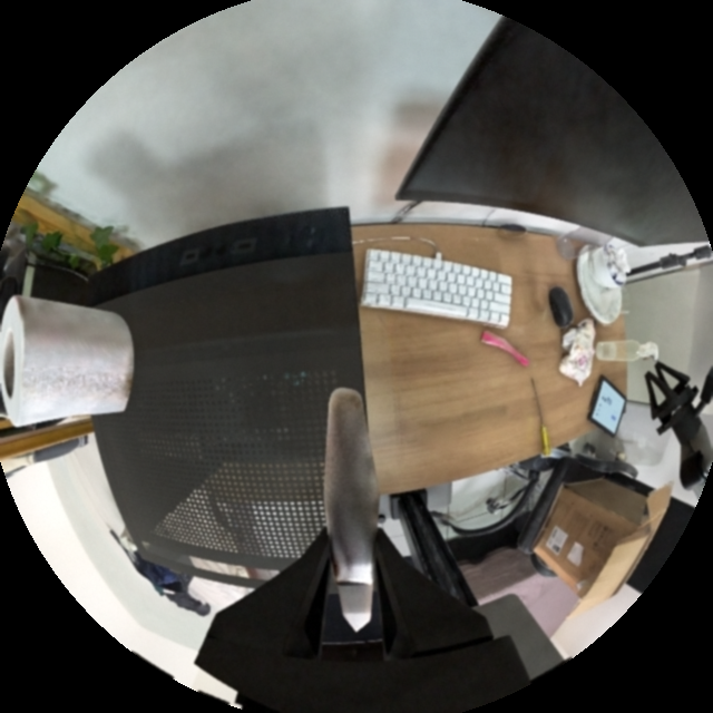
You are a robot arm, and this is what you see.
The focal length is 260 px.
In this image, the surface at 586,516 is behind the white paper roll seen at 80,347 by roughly 438mm.
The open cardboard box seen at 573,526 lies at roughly 569mm from the camera.
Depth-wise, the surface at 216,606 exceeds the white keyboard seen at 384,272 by 207mm.
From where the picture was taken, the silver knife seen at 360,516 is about 88mm away.
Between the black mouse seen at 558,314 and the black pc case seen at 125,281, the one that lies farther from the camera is the black mouse.
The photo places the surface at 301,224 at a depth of 156mm.
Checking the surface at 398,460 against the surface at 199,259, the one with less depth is the surface at 199,259.
